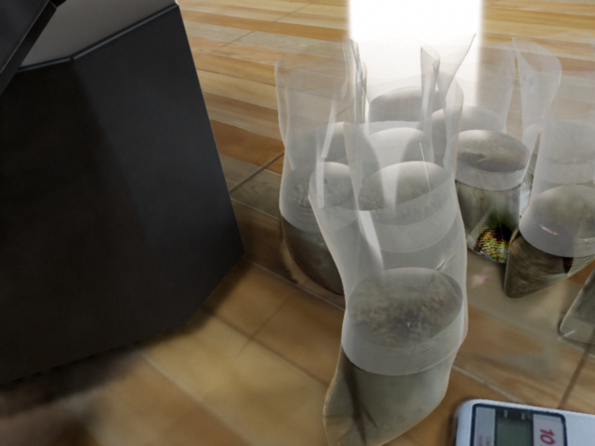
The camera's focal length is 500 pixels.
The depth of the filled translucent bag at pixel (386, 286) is 27.9 centimeters.
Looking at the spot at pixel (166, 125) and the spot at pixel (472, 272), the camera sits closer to the spot at pixel (166, 125).
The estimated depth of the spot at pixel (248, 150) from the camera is 66.7 centimeters.
